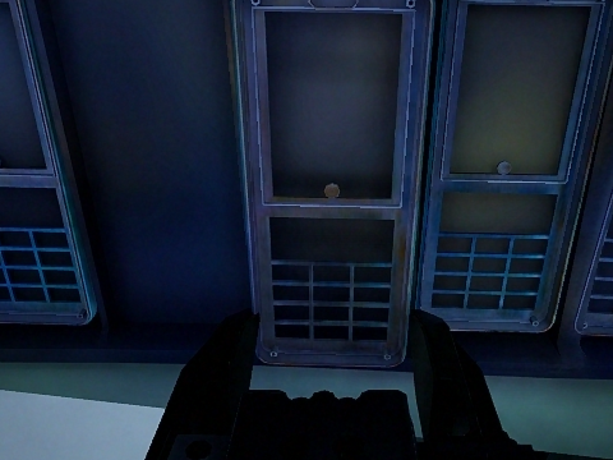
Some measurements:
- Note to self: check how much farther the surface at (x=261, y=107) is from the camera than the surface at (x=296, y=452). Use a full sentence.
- The front-to-back separation from the surface at (x=296, y=452) back to the surface at (x=261, y=107) is 0.062 m.
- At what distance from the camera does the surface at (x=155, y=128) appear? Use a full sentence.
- The range from the camera to the surface at (x=155, y=128) is 0.194 m.
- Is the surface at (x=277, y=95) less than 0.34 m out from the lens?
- yes
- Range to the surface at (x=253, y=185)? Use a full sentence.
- The distance between the camera and the surface at (x=253, y=185) comes out to 0.174 m.
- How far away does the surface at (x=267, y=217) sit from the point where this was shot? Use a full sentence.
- The scene depth at the surface at (x=267, y=217) is 0.179 m.
